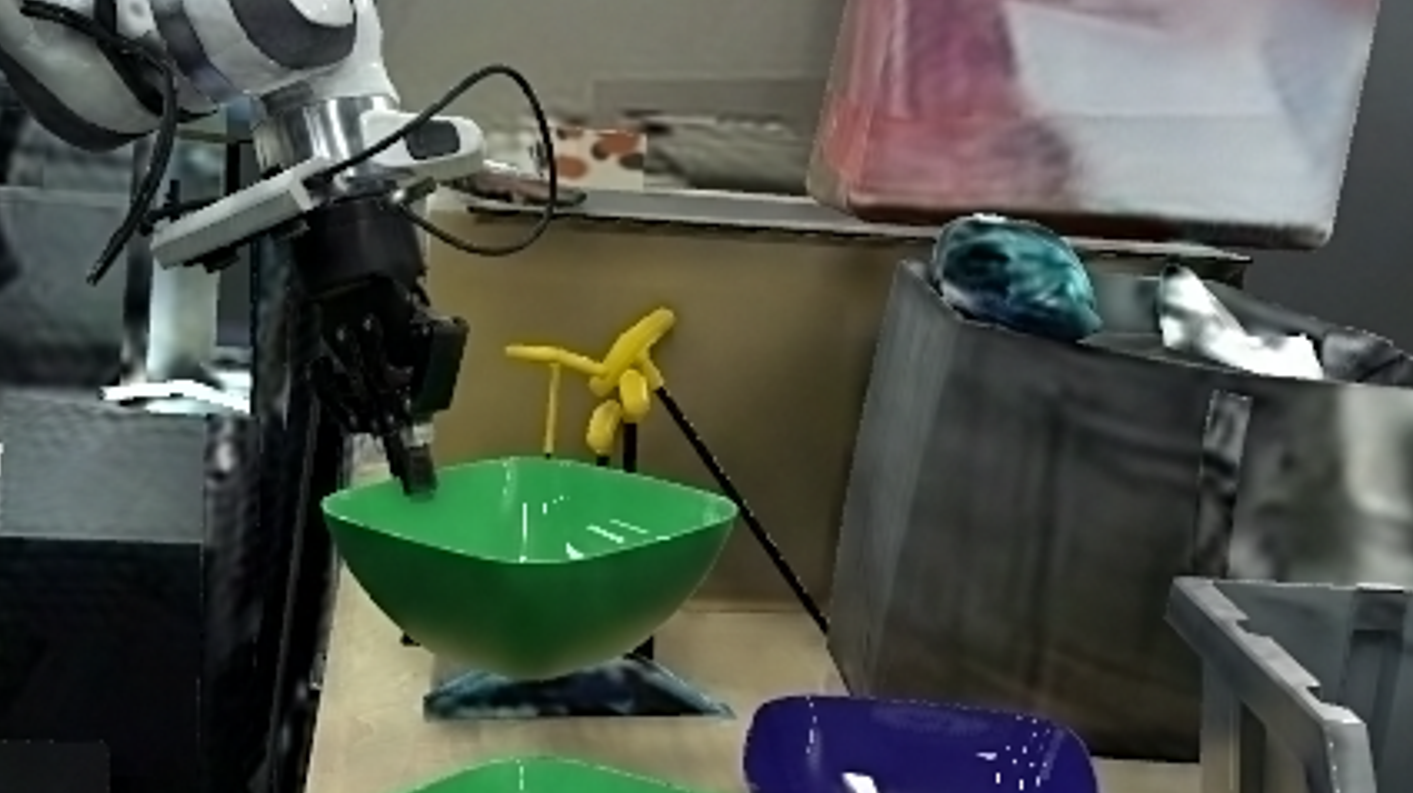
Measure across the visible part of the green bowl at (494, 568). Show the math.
Actual size ≈ 20.1 cm
Edges: (346, 568), (712, 568)
Size in pixels = 712 - 346 = 366 px
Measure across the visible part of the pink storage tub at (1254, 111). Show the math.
Actual size ≈ 47.5 cm
Edges: (830, 72), (1355, 122)
Size in pixels = √((1355 - 830)² + (122 - 72)²) = 527 px
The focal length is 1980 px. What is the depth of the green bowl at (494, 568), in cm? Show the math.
Distance = focal length · actual size / size in pixels = 1980 · 20.1 / 366 = 108.7 cm
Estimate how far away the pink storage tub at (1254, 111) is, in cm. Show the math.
Distance = focal length · actual size / size in pixels = 1980 · 47.5 / 527 = 178.5 cm
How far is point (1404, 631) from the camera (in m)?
1.218
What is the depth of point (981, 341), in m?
1.268
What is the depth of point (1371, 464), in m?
1.303
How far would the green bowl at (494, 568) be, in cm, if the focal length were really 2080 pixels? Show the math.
Distance = focal length · actual size / size in pixels = 2080 · 20.1 / 366 = 114.2 cm
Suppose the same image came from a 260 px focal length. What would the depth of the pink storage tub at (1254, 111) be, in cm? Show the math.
Distance = focal length · actual size / size in pixels = 260 · 47.5 / 527 = 23.4 cm
